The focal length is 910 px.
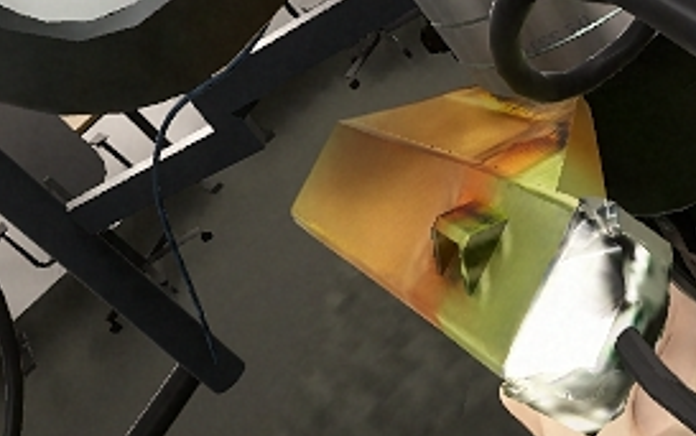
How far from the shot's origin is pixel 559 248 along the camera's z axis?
162 mm

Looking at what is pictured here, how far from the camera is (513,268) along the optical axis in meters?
0.173

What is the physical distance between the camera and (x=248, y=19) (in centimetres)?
19.1

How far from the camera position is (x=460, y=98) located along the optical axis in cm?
25.1

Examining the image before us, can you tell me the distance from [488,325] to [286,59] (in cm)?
42.6

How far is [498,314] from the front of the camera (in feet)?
0.563

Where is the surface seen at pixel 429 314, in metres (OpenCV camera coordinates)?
(0.018, 0.021, 0.196)

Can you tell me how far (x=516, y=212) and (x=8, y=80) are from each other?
0.101 metres

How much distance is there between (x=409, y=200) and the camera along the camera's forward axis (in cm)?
22.2

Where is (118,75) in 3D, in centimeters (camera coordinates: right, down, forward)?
(-4.3, -2.8, 18.7)

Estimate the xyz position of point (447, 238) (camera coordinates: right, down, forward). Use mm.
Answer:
(21, 4, 193)

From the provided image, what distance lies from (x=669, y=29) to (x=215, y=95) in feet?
1.785

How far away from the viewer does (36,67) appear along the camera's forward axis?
0.185 m

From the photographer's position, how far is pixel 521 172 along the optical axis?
19.1 centimetres

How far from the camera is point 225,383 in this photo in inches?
29.69

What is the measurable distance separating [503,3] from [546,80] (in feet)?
0.109
